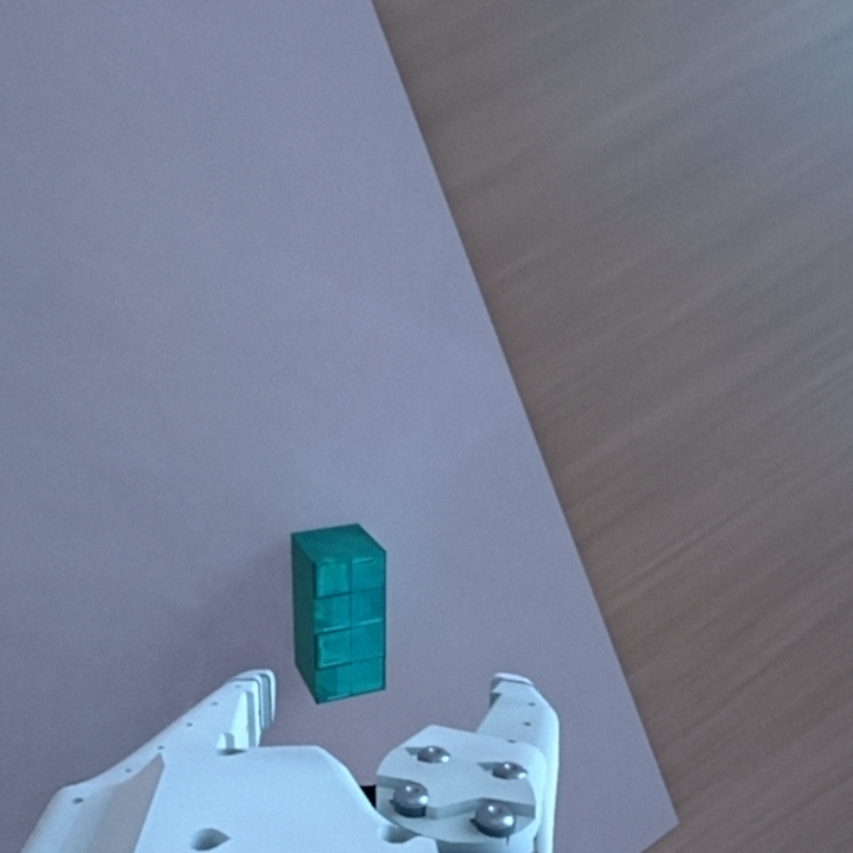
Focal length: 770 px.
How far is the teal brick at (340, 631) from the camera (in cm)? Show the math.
True span: about 4.5 cm
Opposite edges: (337, 526), (342, 699)
Span in the image = sqrt((342 - 337)^2 + (699 - 526)^2) = 173 px
Depth = focal length * true span / span in the image = 770 * 4.5 / 173 = 20.0 cm
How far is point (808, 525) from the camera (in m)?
0.274
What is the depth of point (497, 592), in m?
0.235
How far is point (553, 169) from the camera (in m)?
0.206
